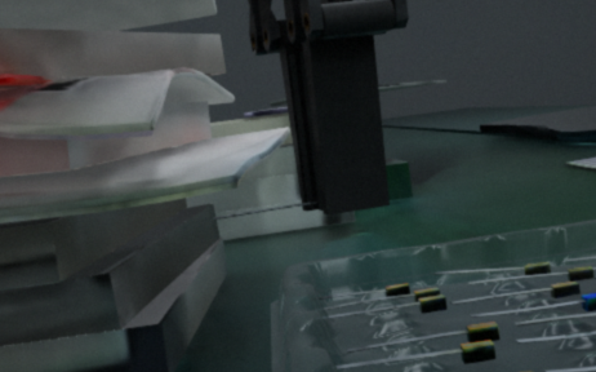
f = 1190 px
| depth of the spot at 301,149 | 43 centimeters. |
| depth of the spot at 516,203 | 99 centimeters. |
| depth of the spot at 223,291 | 73 centimeters. |
